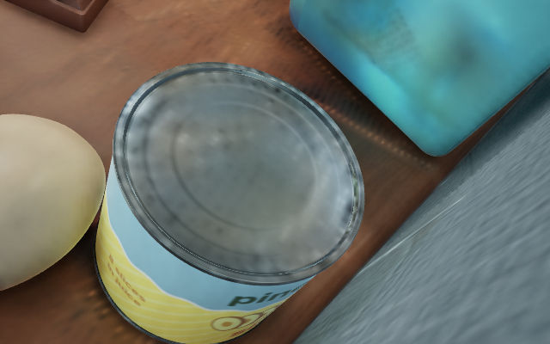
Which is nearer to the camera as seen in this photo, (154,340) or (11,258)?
(11,258)

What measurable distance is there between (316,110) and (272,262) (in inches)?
2.03

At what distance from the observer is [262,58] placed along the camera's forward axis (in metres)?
0.22

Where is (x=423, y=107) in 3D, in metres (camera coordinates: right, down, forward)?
(0.065, -0.029, 0.204)

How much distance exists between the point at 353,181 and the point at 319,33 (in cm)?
11.8

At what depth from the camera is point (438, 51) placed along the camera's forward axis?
0.19 m

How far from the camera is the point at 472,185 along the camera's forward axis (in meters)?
0.14

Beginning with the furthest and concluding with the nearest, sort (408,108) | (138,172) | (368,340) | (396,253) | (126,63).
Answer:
1. (408,108)
2. (126,63)
3. (396,253)
4. (138,172)
5. (368,340)

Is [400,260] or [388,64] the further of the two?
[388,64]

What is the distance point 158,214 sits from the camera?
0.10 meters

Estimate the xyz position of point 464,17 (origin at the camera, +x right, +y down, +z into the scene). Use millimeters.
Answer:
(71, -58, 174)

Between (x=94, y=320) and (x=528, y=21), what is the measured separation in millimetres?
171

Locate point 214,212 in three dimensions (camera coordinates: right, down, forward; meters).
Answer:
(-0.014, 0.009, 0.105)

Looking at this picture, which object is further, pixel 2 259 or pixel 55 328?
pixel 55 328

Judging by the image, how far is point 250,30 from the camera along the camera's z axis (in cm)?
23.2

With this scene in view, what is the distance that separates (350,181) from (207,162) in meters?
0.04

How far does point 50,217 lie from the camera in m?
0.12

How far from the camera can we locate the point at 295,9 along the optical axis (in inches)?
8.84

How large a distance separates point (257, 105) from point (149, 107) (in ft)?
0.10

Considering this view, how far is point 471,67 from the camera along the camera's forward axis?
0.18 metres

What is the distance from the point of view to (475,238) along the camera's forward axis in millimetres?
83

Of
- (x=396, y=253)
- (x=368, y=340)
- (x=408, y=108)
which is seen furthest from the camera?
(x=408, y=108)

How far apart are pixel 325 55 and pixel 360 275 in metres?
0.11
